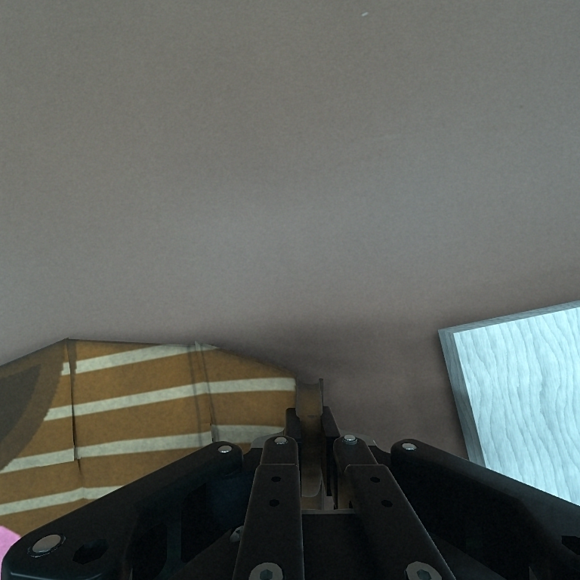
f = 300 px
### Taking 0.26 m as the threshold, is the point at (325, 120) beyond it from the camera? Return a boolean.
false

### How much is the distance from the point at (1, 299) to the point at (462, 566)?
0.273 m

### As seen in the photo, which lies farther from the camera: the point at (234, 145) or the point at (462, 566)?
the point at (234, 145)

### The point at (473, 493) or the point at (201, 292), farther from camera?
the point at (201, 292)

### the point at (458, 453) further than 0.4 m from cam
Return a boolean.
false

